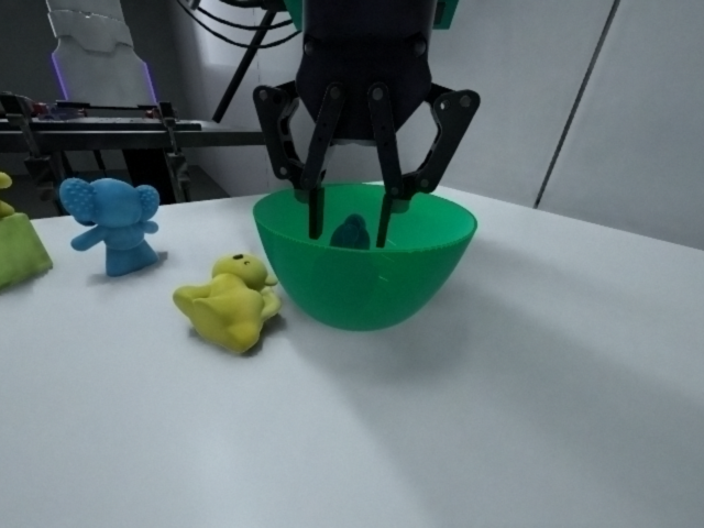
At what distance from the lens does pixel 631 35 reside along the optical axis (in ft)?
1.32

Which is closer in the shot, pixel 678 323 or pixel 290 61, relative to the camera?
pixel 678 323

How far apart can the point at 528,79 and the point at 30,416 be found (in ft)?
2.36

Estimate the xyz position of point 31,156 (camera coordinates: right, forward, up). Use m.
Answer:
(-0.477, 0.349, 0.158)

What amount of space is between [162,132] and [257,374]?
0.49m

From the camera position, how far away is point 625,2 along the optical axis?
0.40 m

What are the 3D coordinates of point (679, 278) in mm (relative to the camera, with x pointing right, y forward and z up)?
(336, 321, -16)

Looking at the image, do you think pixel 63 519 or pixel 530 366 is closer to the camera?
pixel 63 519

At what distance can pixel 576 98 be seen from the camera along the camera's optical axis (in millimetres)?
461

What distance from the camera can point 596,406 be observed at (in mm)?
168

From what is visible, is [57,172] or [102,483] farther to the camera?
[57,172]

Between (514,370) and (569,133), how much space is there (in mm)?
472

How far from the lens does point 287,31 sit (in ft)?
3.56

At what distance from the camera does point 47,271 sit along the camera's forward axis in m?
0.23

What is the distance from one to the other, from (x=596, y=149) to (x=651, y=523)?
504 millimetres

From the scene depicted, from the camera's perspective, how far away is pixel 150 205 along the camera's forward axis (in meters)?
0.25

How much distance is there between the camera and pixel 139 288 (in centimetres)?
22.2
